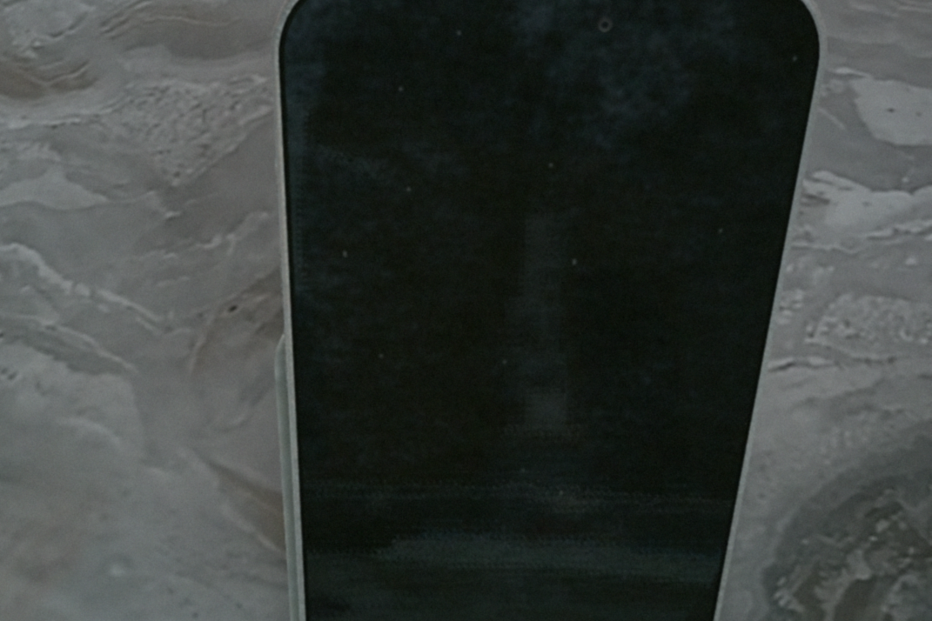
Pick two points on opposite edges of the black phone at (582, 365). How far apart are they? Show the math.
Actual span ≈ 7.1 cm
Endpoints: (285, 363), (767, 367)
Span in pixels = √((767 - 285)² + (367 - 363)²) = 482 px
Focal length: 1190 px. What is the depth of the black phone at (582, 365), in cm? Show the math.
Depth = focal length × actual span / span in pixels = 1190 × 7.1 / 482 = 17.5 cm
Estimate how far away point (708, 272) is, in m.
0.17
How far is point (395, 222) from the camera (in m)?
0.17
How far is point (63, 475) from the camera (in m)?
0.27
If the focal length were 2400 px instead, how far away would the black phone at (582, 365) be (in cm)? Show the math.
Depth = focal length × actual span / span in pixels = 2400 × 7.1 / 482 = 35.4 cm
